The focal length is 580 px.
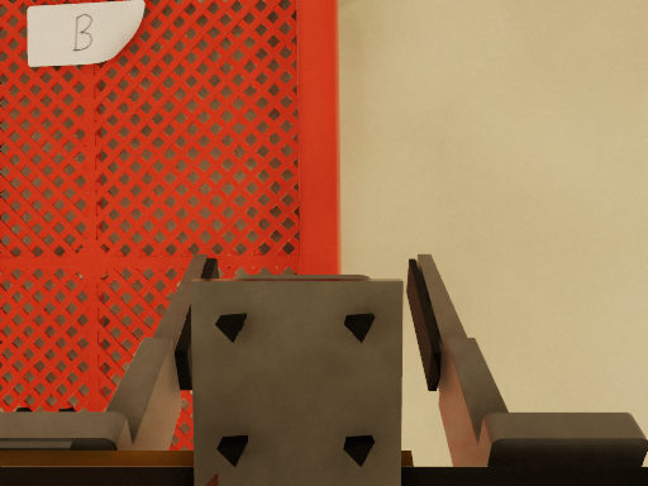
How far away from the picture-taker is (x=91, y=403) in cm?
30.2

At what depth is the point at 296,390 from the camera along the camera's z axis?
7.5 cm

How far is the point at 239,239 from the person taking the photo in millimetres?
292

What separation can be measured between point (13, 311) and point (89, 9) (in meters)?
0.161

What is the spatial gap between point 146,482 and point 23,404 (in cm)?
26.2

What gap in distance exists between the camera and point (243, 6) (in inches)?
11.45

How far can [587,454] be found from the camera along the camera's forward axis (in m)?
0.101

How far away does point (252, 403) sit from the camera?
0.247 feet

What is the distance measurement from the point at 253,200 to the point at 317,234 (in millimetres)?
101

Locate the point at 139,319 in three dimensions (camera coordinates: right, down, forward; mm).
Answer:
(-94, 39, 299)

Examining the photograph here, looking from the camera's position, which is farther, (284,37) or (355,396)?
(284,37)

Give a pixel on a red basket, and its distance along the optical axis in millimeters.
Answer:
[319, 184], 198 millimeters

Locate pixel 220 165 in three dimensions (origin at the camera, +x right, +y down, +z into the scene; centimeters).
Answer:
(-5.2, -3.9, 29.4)

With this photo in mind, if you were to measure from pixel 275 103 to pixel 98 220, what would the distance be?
110mm

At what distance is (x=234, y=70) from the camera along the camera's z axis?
0.292 m

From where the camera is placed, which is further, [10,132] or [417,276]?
[10,132]

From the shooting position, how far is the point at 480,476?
0.289 ft

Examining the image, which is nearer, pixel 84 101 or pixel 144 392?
pixel 144 392
